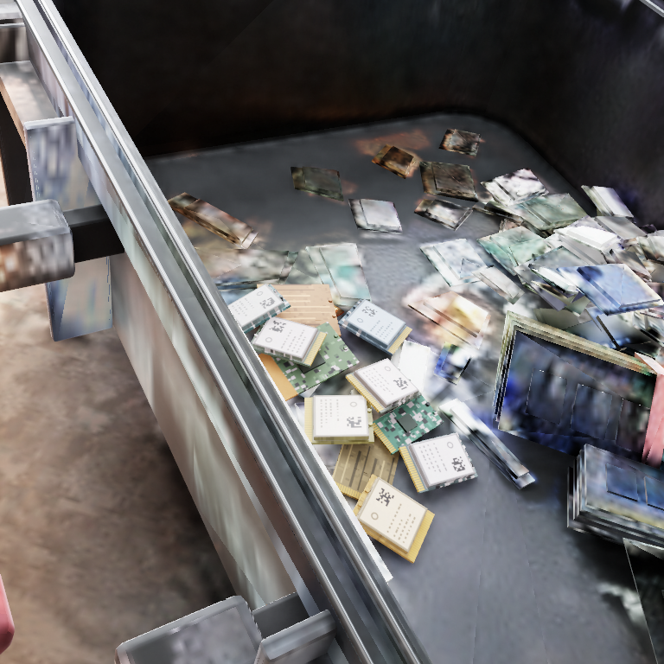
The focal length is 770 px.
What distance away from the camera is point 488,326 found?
31.6 cm

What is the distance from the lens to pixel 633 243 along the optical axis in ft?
1.097

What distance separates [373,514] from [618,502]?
0.076 metres

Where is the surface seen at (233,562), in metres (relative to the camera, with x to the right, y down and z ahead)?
(-0.027, 0.064, 0.213)

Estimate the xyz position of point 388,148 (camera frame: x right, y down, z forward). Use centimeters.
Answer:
(2.8, -9.2, 38.6)

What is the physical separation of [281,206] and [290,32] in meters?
0.075

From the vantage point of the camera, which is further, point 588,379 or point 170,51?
point 170,51

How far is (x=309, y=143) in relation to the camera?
1.242ft

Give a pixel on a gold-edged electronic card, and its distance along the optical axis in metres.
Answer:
(411, 526), 0.243 metres

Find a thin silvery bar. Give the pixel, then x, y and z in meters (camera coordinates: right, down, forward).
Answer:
(483, 433), at (0.054, 0.036, 0.275)

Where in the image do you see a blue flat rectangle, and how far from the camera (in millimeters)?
(603,286), 284 millimeters

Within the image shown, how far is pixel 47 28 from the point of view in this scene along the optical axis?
0.232 metres

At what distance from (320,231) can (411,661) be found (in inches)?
9.26

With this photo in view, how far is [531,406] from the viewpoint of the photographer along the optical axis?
26.1 cm

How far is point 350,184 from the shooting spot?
36.3 cm

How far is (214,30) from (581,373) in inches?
7.86

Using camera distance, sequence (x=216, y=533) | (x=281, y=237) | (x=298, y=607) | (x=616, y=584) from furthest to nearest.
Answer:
(x=281, y=237)
(x=616, y=584)
(x=216, y=533)
(x=298, y=607)

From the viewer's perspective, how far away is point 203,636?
0.143 meters

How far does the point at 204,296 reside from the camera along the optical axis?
6.57 inches

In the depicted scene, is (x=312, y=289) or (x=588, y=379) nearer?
(x=588, y=379)

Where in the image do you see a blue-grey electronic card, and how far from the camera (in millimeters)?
(393, 329), 296 millimeters
